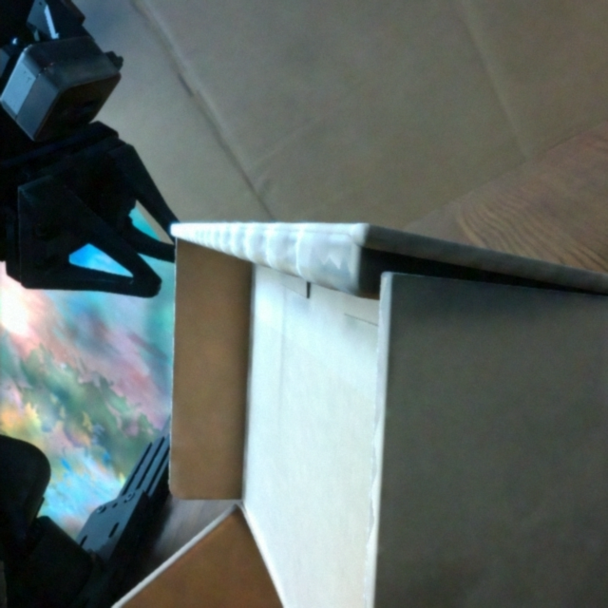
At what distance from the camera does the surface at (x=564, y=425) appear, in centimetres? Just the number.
4.1

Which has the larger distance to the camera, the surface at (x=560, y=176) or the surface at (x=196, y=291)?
surface at (x=560, y=176)

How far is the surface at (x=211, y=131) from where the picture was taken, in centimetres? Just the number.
76.4

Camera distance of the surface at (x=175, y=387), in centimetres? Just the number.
22.6

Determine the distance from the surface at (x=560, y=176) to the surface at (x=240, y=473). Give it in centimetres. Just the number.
57.8

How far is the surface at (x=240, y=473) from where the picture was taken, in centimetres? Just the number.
24.2

